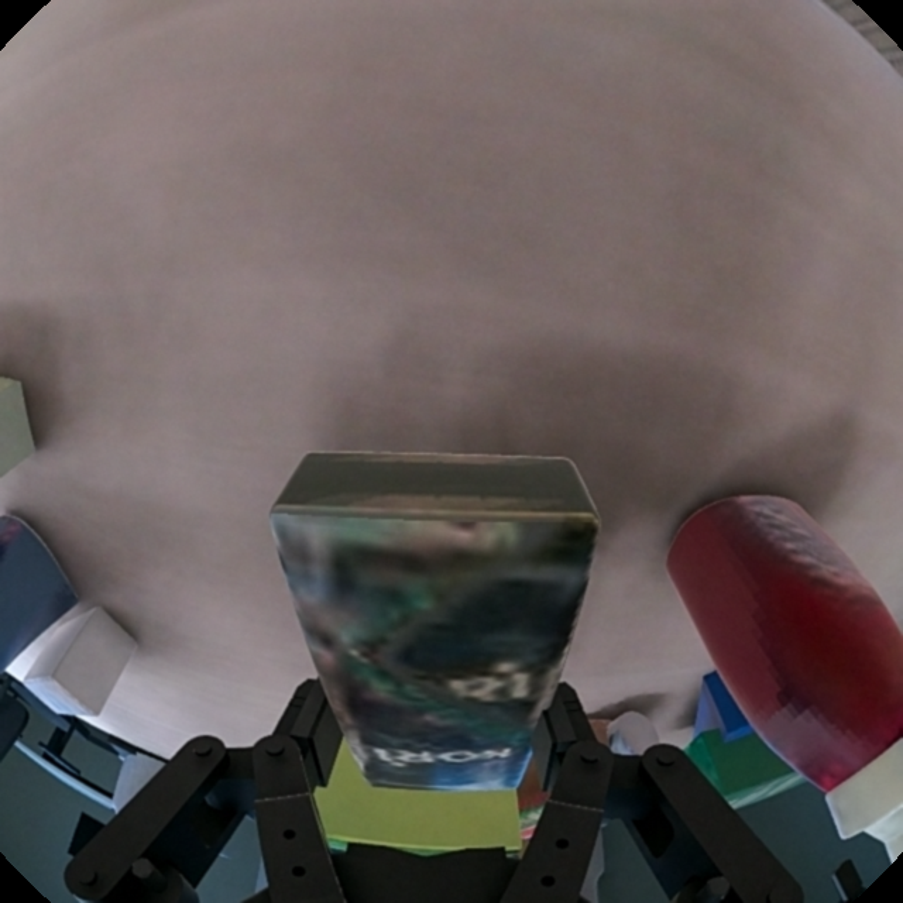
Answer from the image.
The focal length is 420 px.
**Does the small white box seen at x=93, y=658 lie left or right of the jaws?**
Left

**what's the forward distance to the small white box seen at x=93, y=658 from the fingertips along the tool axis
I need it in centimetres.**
Approx. 3.4 cm

